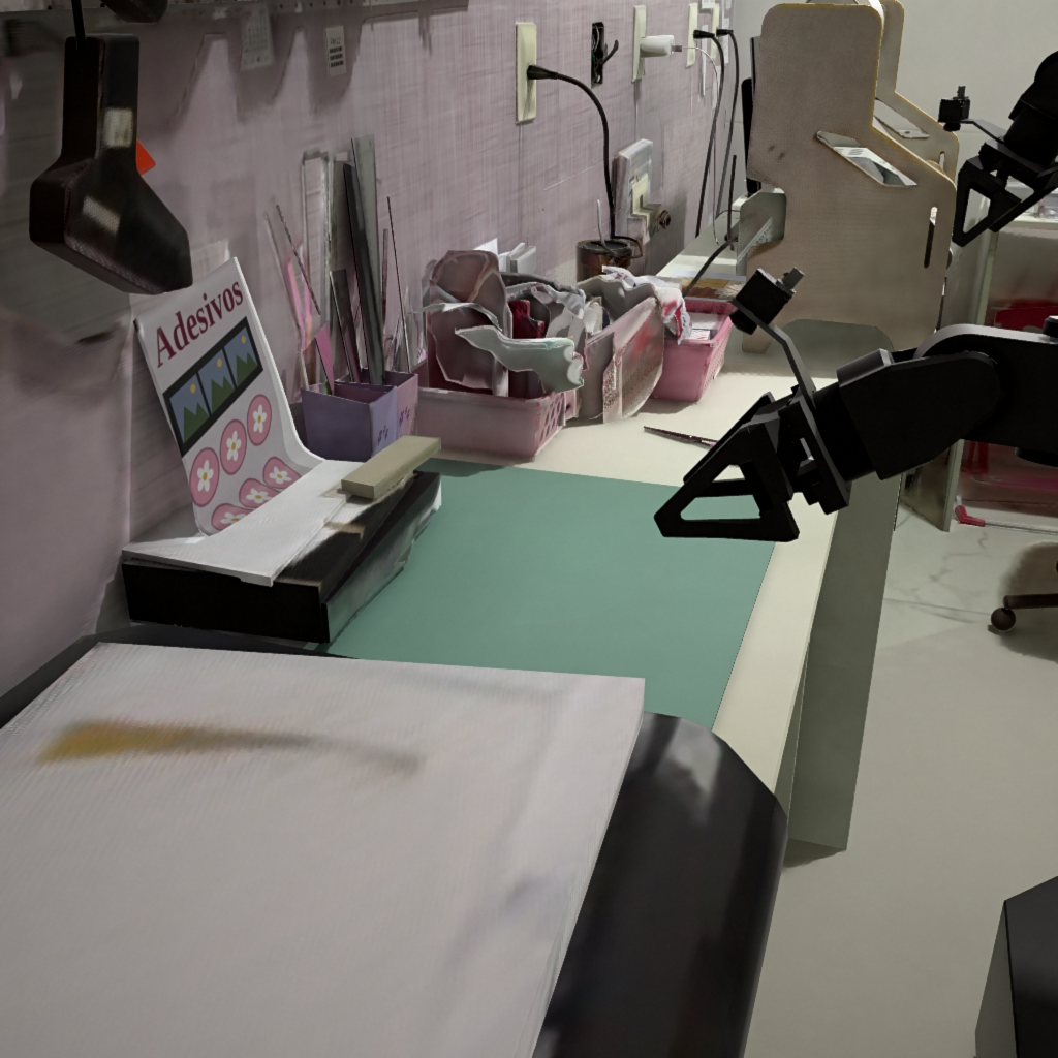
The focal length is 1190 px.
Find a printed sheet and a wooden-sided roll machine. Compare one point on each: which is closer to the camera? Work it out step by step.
Printed sheet: at (213, 339), depth ≈ 94.4 cm
Wooden-sided roll machine: at (843, 244), depth ≈ 149.8 cm
Comparison: 94.4 < 149.8
Closer: printed sheet
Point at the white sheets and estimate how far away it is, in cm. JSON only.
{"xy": [288, 523], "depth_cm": 93.1}
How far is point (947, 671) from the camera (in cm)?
228.2
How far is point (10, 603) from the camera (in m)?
0.783
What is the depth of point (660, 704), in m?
0.815
